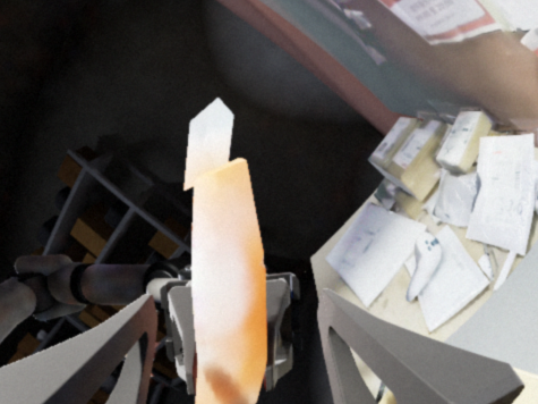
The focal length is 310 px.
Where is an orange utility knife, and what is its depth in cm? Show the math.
Location: (221, 228)
Edge pixels: (191, 263), (262, 260)
Size in pixels = √((262 - 191)² + (263 - 260)²) = 71 px
Physical size ≈ 3.0 cm
Distance from the camera = focal length × physical size / size in pixels = 310 × 3.0 / 71 = 13.1 cm
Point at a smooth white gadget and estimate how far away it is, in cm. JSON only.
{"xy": [428, 263], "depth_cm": 44.1}
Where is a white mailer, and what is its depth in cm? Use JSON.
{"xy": [435, 301], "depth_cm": 39.4}
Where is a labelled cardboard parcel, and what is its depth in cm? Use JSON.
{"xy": [381, 162], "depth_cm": 67.4}
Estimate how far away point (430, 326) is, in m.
0.37
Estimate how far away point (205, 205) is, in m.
0.12
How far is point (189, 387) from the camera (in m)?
0.12
